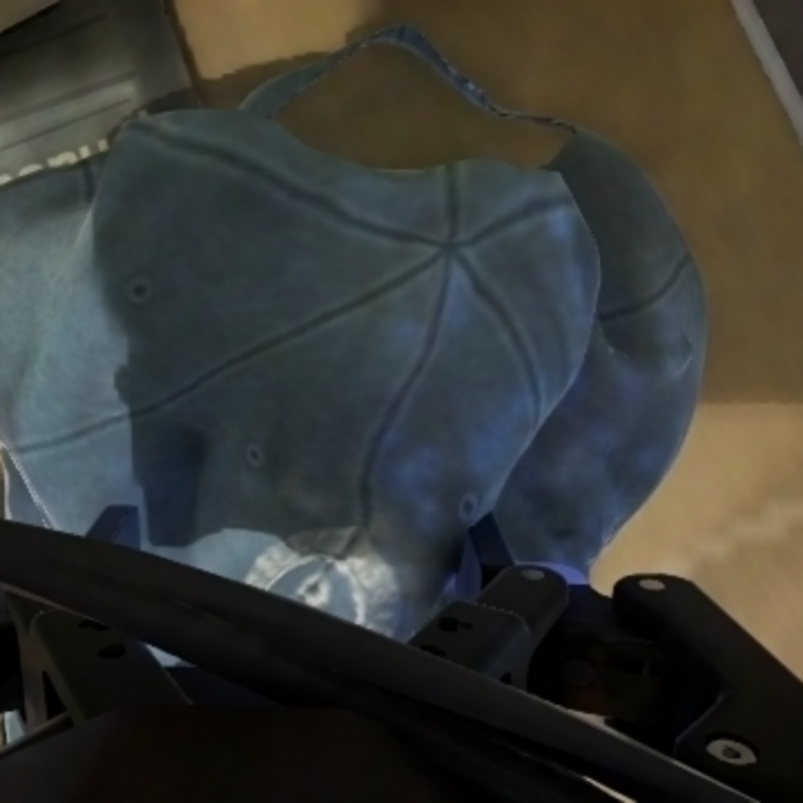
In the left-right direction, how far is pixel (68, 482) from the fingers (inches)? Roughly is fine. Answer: Left 2 inches
